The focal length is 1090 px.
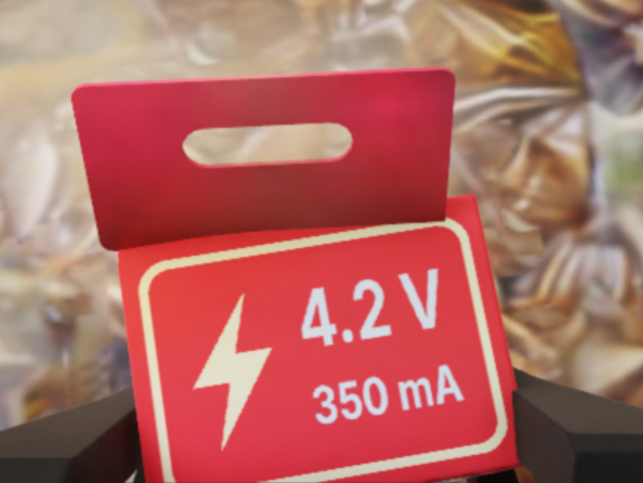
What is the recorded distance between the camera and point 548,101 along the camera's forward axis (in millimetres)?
281

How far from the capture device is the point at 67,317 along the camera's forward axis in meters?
0.27

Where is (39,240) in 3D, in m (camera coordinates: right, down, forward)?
(-0.070, 0.000, 0.272)

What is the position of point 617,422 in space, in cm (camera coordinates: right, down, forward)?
(3.7, 2.3, 13.6)

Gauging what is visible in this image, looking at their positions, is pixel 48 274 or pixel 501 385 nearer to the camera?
pixel 501 385

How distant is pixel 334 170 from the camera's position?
15.8 centimetres

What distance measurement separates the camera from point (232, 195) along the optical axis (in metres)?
0.16

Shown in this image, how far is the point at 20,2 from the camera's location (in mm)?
290

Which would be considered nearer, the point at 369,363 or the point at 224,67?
the point at 369,363

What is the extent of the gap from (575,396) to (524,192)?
12.6cm

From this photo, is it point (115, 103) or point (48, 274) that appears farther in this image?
point (48, 274)

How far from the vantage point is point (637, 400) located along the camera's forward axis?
26.0cm

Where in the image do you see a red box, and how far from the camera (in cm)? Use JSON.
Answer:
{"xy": [235, 361], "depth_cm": 16.0}

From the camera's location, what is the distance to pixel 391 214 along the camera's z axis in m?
0.16

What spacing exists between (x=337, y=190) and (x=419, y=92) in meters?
0.02

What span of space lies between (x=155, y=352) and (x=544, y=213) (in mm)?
141

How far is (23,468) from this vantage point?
0.13 m

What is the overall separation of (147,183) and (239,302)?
2.2 cm
